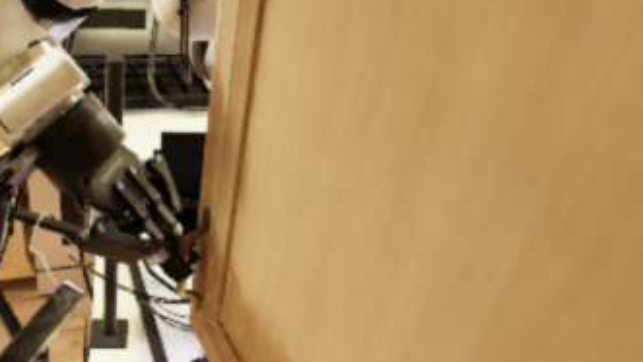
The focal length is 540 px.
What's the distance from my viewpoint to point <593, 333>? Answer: 20.6 centimetres.
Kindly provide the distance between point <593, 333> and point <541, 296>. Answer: 1.9 centimetres.
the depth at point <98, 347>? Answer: 109.3 centimetres.
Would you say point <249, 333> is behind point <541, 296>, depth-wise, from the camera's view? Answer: Yes.
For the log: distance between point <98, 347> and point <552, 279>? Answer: 109.1 centimetres.
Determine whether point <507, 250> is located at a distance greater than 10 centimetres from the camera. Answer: Yes.
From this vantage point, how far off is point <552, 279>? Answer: 21.5 centimetres.
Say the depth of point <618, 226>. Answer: 19.3 centimetres.
